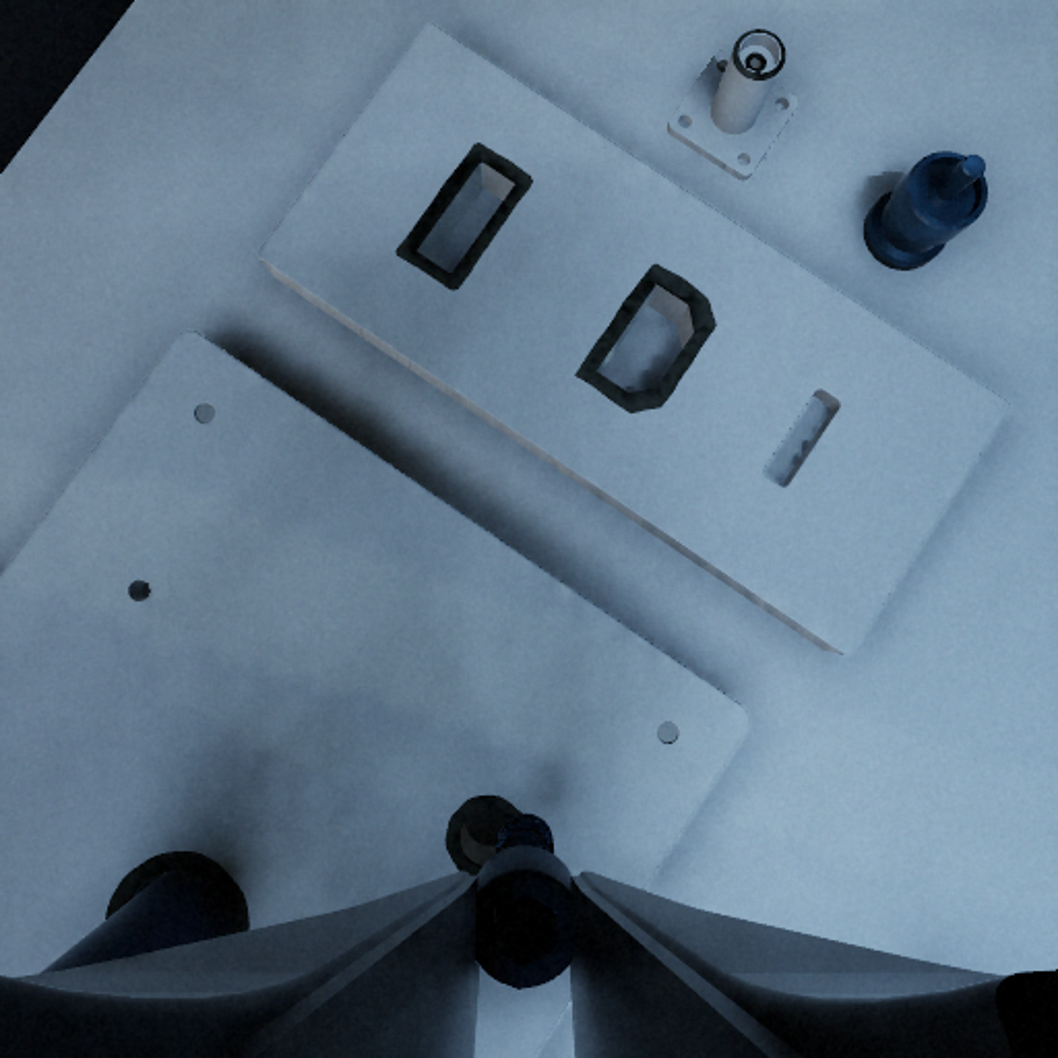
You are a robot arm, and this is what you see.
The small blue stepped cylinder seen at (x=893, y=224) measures 1.3 centimeters across.
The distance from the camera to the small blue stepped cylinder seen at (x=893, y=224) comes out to 12.5 centimeters.
